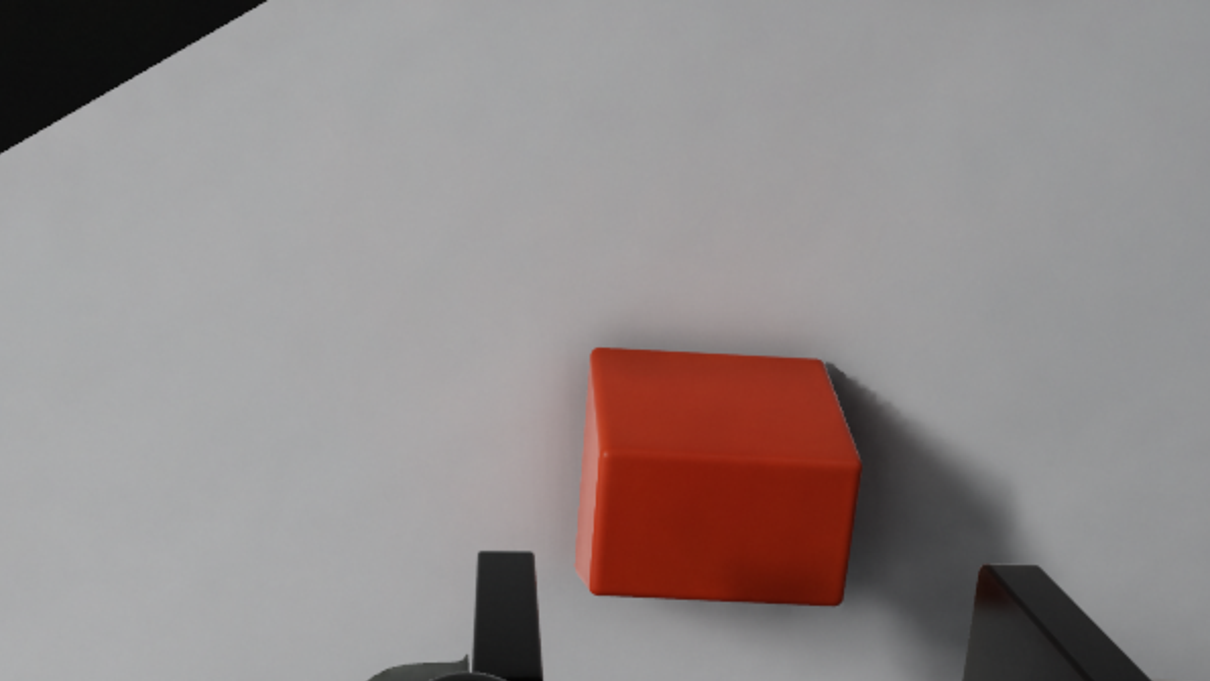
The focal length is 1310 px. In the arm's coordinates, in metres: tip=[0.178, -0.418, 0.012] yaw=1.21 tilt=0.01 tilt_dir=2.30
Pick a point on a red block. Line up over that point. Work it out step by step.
Red block: pixel (731, 486)
Where the gripper would land: (710, 542)
Gap right in the image ≈ 0.002 m
Gap up in the image ≈ 0.008 m
Image right, in the arm's axes = (cos(yaw), sin(yaw)) = (cos(1.21), sin(1.21)) = (0.353, 0.936)
Image up, in the arm's axes = (-sin(yaw), cos(yaw)) = (-0.936, 0.353)
Move = gap right × image right + gap up × image up = 0.002 × (0.353, 0.936) + 0.008 × (-0.936, 0.353) = (-0.007, 0.005) m
New position = tip + move = (0.178, -0.418) + (-0.007, 0.005) = (0.171, -0.413) m
Length of the move = √((-0.007)² + 0.005²) = 0.009 m
Lined up before the move (within 0.02 m)? 0.009 < 0.02, so yes
